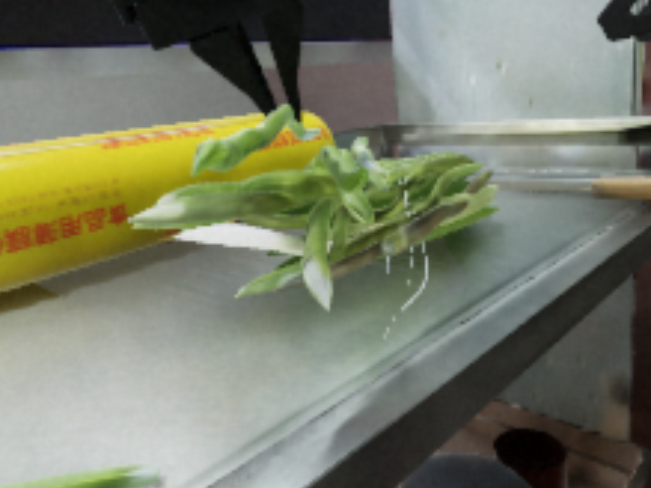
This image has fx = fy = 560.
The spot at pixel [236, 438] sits 18 cm from the camera.
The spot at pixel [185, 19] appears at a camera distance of 24 cm.
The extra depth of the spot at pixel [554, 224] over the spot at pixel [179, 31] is 15 cm.
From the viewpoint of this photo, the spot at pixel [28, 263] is 34 cm away.
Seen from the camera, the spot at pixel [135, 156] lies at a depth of 39 cm.
